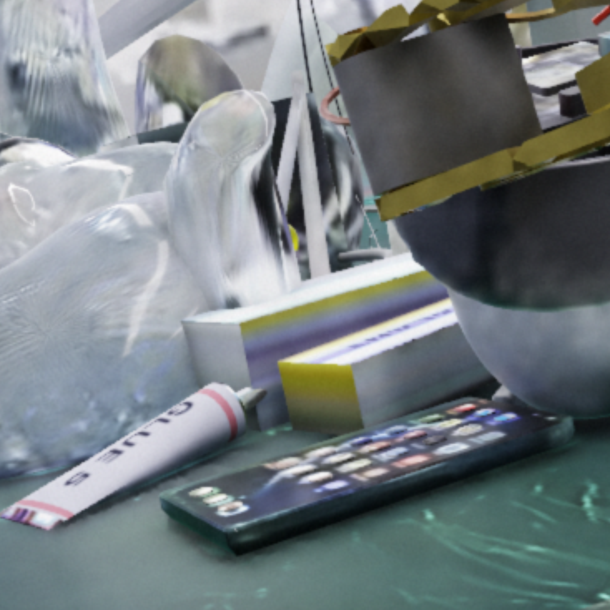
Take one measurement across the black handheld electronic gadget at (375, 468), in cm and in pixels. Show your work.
True size ≈ 16.9 cm
Endpoints: (187, 527), (556, 412)
Apparent size = √((556 − 187)² + (527 − 412)²) = 387 px
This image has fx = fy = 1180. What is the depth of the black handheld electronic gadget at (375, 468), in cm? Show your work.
Distance = focal length × true size / apparent size = 1180 × 16.9 / 387 = 51.5 cm
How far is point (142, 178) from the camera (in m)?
0.89
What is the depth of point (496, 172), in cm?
19.4
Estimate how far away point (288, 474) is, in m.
0.50
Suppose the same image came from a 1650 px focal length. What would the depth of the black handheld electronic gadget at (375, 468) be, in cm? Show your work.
Distance = focal length × true size / apparent size = 1650 × 16.9 / 387 = 72.1 cm
